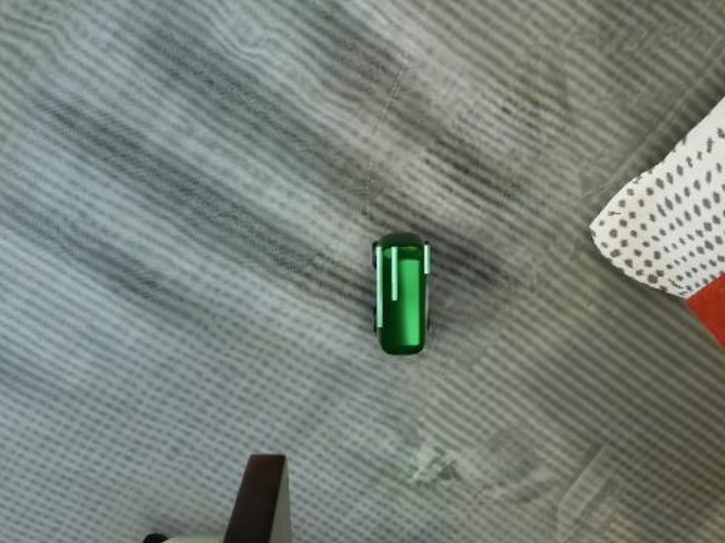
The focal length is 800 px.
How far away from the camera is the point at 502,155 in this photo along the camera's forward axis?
1.277 ft

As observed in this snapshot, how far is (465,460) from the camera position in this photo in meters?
0.444

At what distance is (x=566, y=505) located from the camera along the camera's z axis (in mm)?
449

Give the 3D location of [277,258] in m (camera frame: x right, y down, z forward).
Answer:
(-0.042, -0.007, 0.402)

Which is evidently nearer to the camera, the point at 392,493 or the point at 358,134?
the point at 358,134

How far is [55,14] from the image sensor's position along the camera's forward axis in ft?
1.187

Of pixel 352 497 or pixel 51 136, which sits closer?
pixel 51 136

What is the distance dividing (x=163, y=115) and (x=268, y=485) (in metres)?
0.274

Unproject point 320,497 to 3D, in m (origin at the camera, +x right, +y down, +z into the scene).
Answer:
(-0.024, 0.131, 0.460)

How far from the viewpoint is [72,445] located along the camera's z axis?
0.440 metres

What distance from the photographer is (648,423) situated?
431 millimetres

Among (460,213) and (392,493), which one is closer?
(460,213)

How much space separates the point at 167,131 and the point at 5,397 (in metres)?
0.173

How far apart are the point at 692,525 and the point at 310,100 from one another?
1.047ft

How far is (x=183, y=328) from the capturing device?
0.413m

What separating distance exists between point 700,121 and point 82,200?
0.969ft

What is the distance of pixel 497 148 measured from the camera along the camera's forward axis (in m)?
0.388
